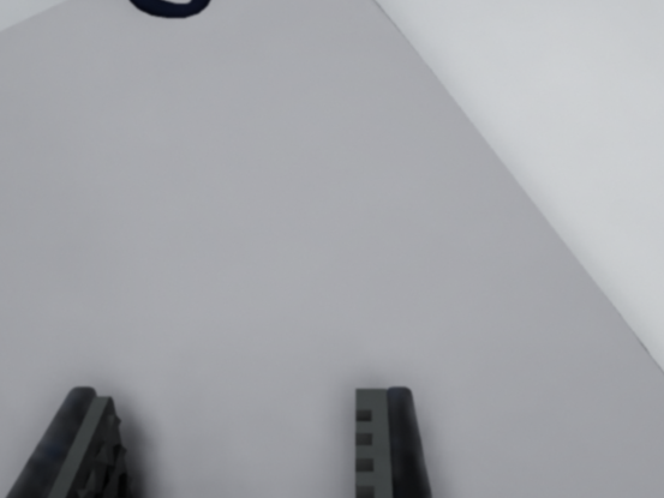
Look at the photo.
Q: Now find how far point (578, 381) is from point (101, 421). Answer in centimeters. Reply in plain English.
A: The distance separating point (101, 421) and point (578, 381) is roughly 6.9 centimeters.
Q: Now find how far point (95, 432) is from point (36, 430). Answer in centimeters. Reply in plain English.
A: The distance separating point (36, 430) and point (95, 432) is roughly 2.5 centimeters.
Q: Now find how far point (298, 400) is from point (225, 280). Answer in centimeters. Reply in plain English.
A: The distance separating point (225, 280) and point (298, 400) is roughly 2.2 centimeters.
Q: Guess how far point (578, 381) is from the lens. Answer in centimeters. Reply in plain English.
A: Seen from the camera, point (578, 381) lies at a depth of 11.1 centimeters.
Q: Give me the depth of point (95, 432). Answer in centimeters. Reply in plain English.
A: Point (95, 432) appears at a camera distance of 9.1 centimeters.
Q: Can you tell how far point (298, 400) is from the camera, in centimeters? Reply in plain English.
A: Point (298, 400) is at a depth of 11.2 centimeters.
